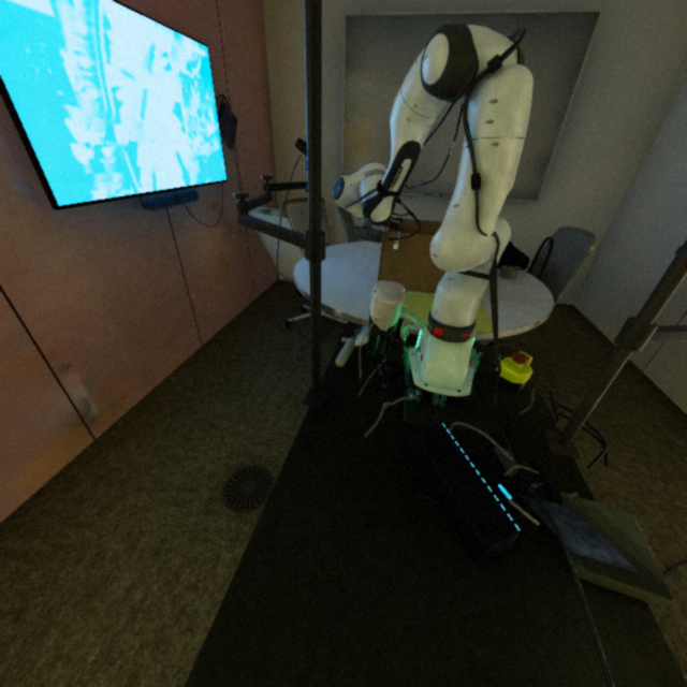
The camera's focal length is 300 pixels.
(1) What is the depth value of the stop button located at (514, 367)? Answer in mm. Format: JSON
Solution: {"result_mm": 814}
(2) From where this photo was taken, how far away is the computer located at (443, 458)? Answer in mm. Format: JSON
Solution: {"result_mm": 561}
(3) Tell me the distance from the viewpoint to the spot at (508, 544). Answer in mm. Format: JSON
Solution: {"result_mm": 464}
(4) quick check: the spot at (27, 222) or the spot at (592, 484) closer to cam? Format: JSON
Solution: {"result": "spot at (27, 222)"}
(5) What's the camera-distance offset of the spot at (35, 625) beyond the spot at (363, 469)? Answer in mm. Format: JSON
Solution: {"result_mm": 322}
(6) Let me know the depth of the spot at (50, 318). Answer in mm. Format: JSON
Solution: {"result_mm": 1228}
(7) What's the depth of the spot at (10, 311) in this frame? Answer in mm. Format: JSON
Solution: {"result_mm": 1095}
